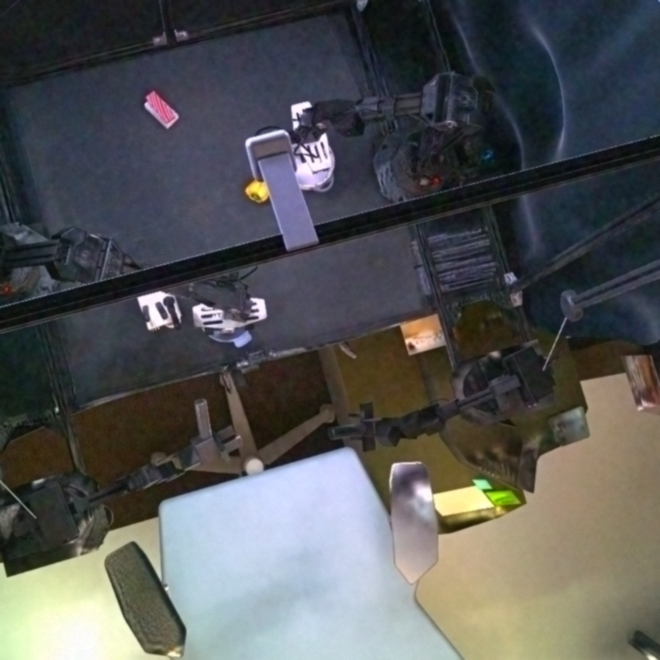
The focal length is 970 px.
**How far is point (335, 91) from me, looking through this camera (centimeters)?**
Close to 226 cm.

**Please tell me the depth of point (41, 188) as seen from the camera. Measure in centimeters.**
About 216 cm from the camera.

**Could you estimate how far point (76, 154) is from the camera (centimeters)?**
218 cm, roughly.

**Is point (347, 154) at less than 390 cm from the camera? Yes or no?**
yes

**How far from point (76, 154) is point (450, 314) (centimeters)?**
Close to 92 cm.

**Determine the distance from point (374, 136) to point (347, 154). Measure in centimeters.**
About 8 cm.

